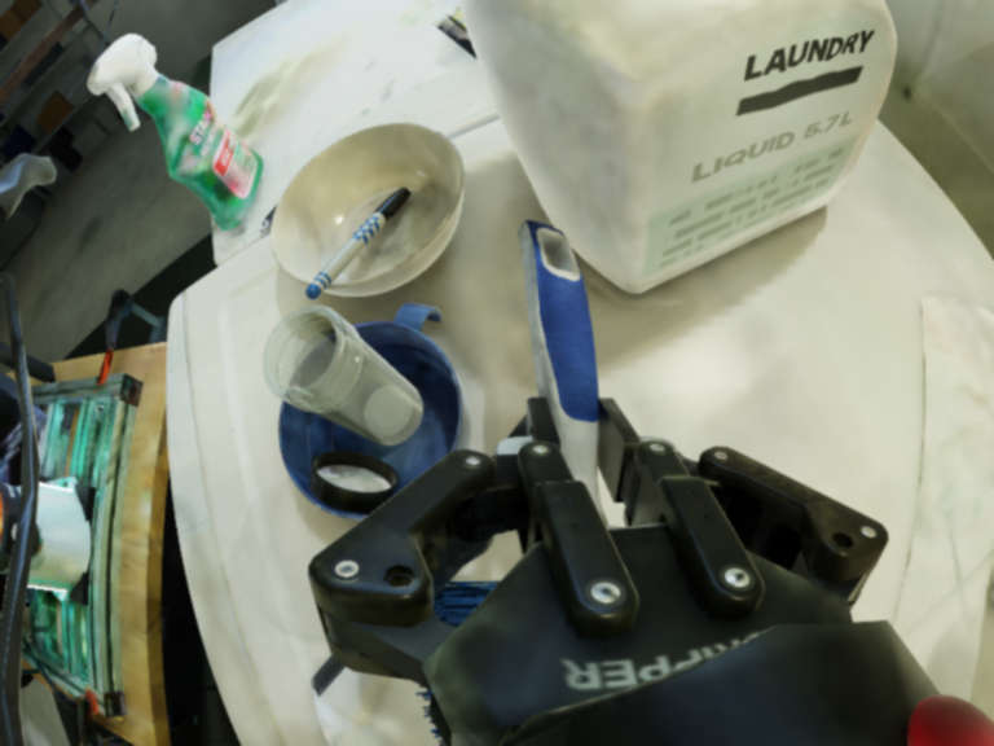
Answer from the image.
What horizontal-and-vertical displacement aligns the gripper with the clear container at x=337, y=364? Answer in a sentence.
Shift it 90 mm left and 16 mm up.
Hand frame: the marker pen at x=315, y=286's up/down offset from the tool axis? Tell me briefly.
Approximately 35 mm up.
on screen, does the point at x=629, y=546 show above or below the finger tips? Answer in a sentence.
The point at x=629, y=546 appears below the finger tips in the camera image.
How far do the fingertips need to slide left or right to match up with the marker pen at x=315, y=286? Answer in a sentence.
I'd say 126 mm left.
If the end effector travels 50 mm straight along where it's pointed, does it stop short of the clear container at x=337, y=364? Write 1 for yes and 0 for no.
0
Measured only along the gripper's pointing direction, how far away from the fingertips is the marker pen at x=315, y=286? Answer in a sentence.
It's 104 mm.
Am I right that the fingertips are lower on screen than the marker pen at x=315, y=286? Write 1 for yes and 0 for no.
1.
